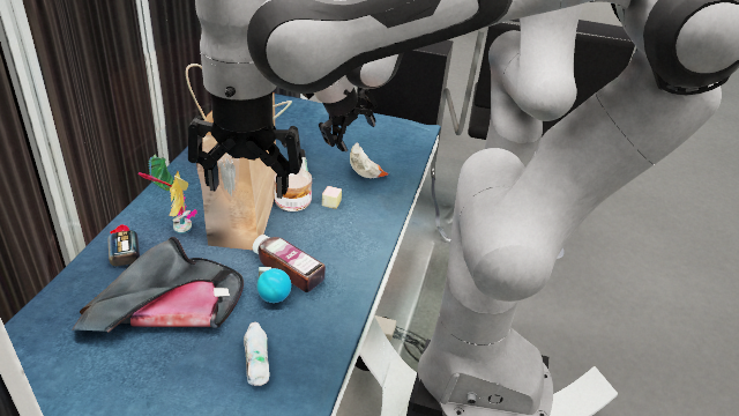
The colourful decoration near x=159, y=177 or the white container near x=260, y=354: which one is farther away from the camera?
the colourful decoration
What's the camera's distance to the blue ball near x=268, y=286 in cm?
around 110.1 cm
If I'm looking through this camera, how far away is the dark brown bottle near x=274, y=254 in cm?
around 118.2 cm
Distance of the black bottle near x=118, y=255 from the lens in cm?
around 116.9 cm
Point x=330, y=59: less than 36 cm from camera?
no
the depth at point x=92, y=332 in cm?
around 105.6 cm
Is point x=453, y=324 more remote from the camera than point x=440, y=51?
no
Tell me how far into the scene point x=72, y=329 sits, measured from the camera. Report lengths in cm.
around 102.5 cm
